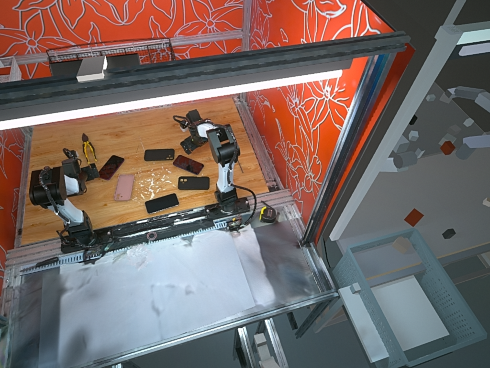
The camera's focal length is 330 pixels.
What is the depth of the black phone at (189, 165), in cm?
175.6
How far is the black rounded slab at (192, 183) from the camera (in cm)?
160.7
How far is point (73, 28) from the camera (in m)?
1.457
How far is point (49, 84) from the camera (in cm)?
53.9
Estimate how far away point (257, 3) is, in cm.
149.3
